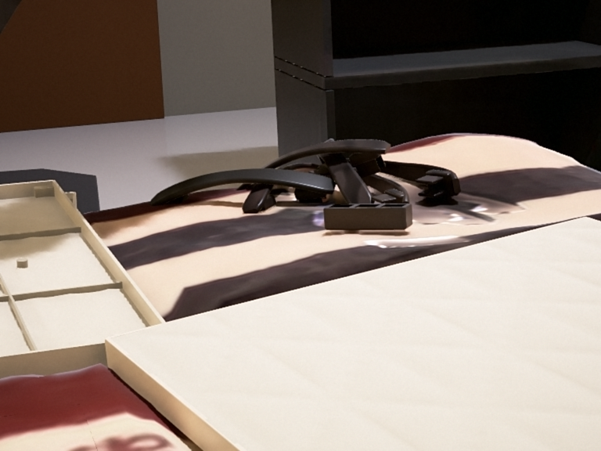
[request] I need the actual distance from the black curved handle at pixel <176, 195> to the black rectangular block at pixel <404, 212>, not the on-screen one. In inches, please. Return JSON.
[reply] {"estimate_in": 7.0}
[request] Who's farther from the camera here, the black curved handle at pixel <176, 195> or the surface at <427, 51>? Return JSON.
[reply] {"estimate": "surface at <427, 51>"}
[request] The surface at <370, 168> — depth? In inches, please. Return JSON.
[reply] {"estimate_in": 29.1}
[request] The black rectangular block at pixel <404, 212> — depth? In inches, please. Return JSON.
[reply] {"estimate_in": 24.9}
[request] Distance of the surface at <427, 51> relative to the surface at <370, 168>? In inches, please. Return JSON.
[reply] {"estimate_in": 49.0}
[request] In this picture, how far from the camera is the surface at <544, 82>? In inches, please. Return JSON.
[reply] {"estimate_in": 82.4}
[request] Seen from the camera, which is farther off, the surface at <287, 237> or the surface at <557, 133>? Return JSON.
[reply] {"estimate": "surface at <557, 133>"}
